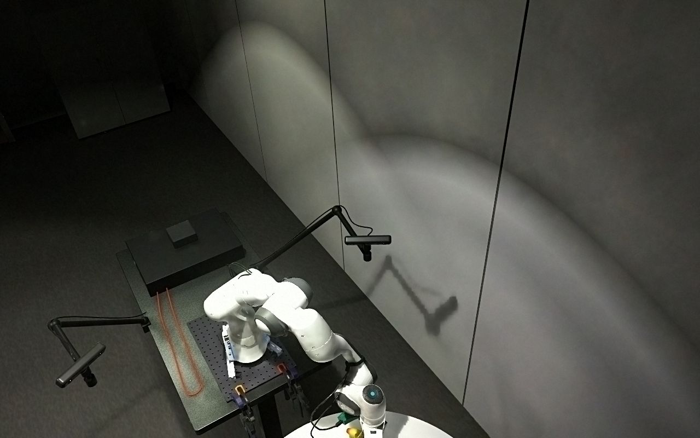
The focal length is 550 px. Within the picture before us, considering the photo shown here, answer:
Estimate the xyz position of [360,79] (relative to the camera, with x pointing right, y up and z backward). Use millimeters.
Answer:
(50, 660, -2591)

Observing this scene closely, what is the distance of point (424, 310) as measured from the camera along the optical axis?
293.3cm

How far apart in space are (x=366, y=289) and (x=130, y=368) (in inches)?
59.00

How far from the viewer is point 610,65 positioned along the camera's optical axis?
1.44 metres

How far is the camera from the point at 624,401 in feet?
6.15

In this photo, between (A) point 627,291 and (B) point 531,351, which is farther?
(B) point 531,351

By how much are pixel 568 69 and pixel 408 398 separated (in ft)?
6.76

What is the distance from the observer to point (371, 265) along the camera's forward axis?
3.33 metres

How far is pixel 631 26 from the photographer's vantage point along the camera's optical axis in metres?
1.35

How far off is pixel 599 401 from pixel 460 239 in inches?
31.83

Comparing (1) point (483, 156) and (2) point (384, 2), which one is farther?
(2) point (384, 2)

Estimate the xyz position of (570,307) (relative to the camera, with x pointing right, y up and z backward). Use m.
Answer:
(0.777, -0.313, -1.931)

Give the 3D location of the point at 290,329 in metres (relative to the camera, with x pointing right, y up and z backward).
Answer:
(-0.192, -0.355, -1.758)

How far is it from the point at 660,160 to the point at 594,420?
1.11 m

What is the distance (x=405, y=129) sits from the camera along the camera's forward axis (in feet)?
7.94

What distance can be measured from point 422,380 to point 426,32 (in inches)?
76.25

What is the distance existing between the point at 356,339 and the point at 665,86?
2385mm

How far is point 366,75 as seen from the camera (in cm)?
253.2

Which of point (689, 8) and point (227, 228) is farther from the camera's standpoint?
point (227, 228)

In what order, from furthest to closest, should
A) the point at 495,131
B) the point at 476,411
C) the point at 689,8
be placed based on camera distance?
1. the point at 476,411
2. the point at 495,131
3. the point at 689,8

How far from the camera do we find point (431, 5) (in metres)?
1.96

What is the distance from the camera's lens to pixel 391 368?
3.18 metres

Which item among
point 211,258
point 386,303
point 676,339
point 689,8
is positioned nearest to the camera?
point 689,8
